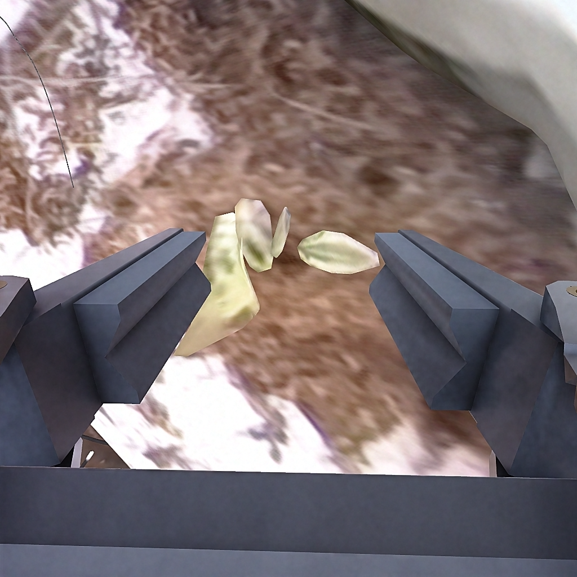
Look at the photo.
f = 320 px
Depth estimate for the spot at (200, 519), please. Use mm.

21 millimeters

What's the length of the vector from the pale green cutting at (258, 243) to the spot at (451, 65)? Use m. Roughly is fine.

0.13 meters

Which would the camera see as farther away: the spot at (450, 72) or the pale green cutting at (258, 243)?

The pale green cutting at (258, 243)

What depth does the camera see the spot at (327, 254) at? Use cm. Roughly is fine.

17 centimeters

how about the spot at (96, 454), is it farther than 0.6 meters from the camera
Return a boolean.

True

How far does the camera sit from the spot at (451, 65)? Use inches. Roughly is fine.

6 inches

